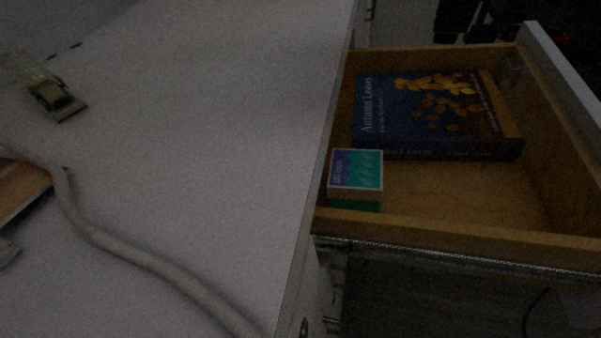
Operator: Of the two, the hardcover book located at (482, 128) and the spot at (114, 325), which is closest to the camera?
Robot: spot at (114, 325)
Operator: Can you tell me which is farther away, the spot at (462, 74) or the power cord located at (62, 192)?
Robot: spot at (462, 74)
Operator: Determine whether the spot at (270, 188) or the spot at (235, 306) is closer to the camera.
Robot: spot at (235, 306)
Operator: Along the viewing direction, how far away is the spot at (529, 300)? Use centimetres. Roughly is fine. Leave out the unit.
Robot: 87
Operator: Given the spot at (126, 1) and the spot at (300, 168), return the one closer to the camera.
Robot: spot at (300, 168)
